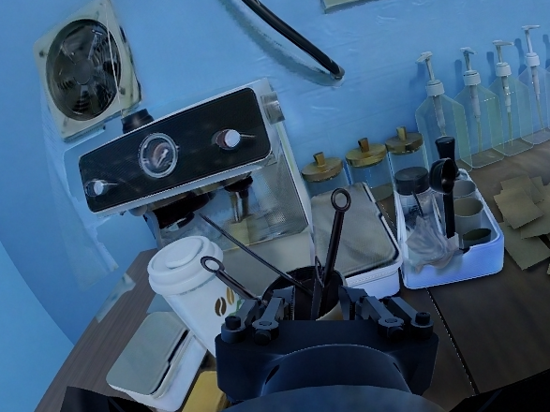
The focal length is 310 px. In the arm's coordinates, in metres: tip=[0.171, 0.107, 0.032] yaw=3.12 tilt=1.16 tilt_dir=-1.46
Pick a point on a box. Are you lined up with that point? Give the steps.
Box: at (185, 369)
Spot straight below the gripper: (320, 299)
Error right in the picture ~ -0.212 m
Error up in the picture ~ 0.039 m (measured parallel to the ground, though from here the point appears below the landing spot)
Picture right, in the arm's axes = (cos(yaw), sin(yaw)) = (cos(3.12), sin(3.12)) = (-1.000, 0.022)
Picture up, in the arm's axes = (-sin(yaw), cos(yaw)) = (-0.022, -1.000)
Move = error right * picture right + error up * picture up = -0.212 * (-1.000, 0.022) + 0.039 * (-0.022, -1.000) = (0.211, -0.044) m
Goal = tip + move = (0.171, 0.107) + (0.211, -0.044) = (0.382, 0.063) m
Distance to move = sqrt(0.211**2 + (-0.044)**2) = 0.216 m
Lined up (within 0.02 m)? 0.216 >= 0.02, so no
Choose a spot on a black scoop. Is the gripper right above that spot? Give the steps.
Black scoop: at (444, 174)
Spot straight below the gripper: (320, 299)
Error right in the picture ~ 0.182 m
Error up in the picture ~ 0.192 m
Picture right, in the arm's axes = (cos(yaw), sin(yaw)) = (cos(3.12), sin(3.12)) = (-1.000, 0.022)
Picture up, in the arm's axes = (-sin(yaw), cos(yaw)) = (-0.022, -1.000)
Move = error right * picture right + error up * picture up = 0.182 * (-1.000, 0.022) + 0.192 * (-0.022, -1.000) = (-0.186, -0.188) m
Goal = tip + move = (0.171, 0.107) + (-0.186, -0.188) = (-0.015, -0.081) m
Distance to move = sqrt((-0.186)**2 + (-0.188)**2) = 0.264 m
Lined up (within 0.02 m)? 0.264 >= 0.02, so no
